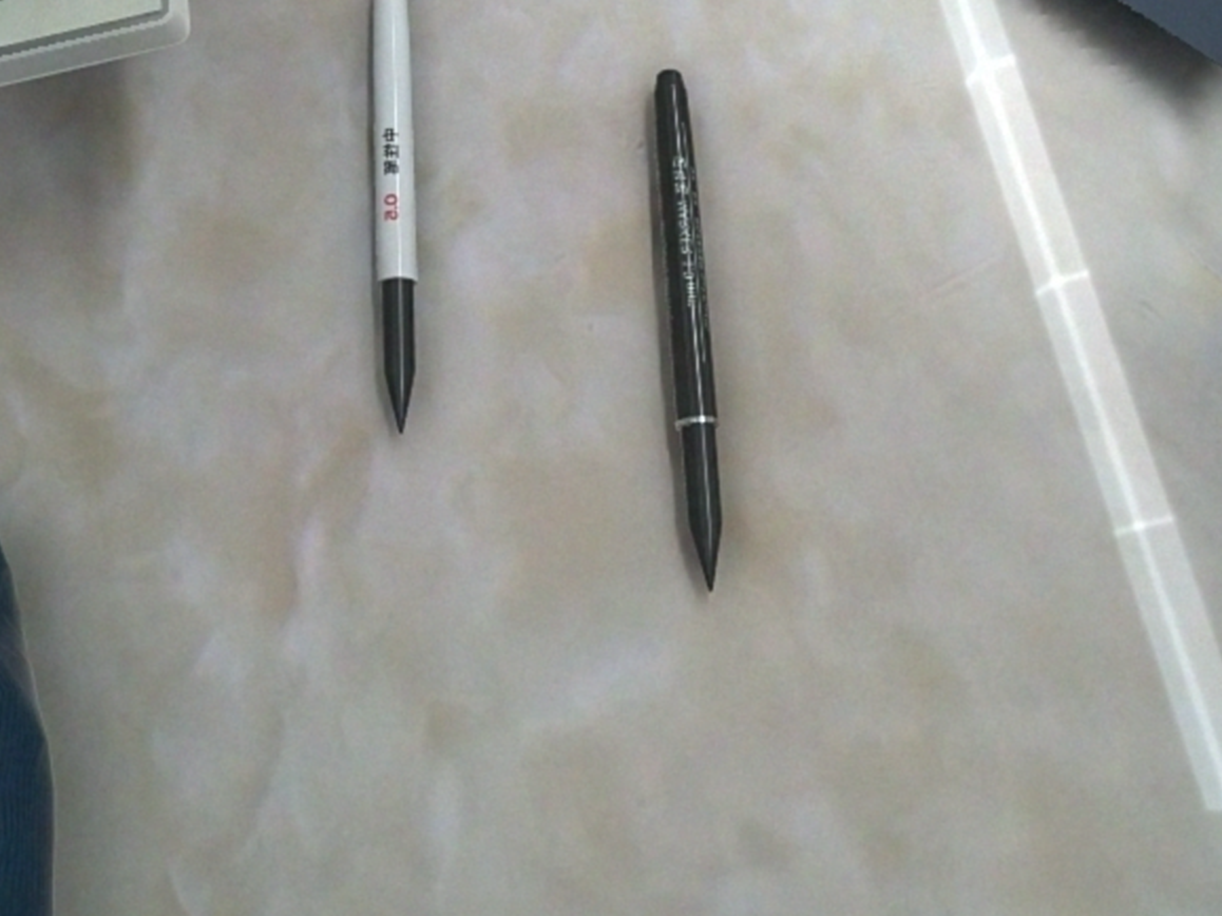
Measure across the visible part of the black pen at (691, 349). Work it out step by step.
True size ≈ 13.7 cm
Edge pixels: (670, 67), (710, 592)
Size in pixels = √((710 − 670)² + (592 − 67)²) = 527 px
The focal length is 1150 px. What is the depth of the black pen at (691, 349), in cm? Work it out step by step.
Depth = focal length × true size ÷ size in pixels = 1150 × 13.7 ÷ 527 = 29.9 cm
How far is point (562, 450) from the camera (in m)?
0.289
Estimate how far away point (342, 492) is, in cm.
28.7
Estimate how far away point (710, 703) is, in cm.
26.9
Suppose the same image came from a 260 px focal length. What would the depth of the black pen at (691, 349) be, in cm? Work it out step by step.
Depth = focal length × true size ÷ size in pixels = 260 × 13.7 ÷ 527 = 6.8 cm
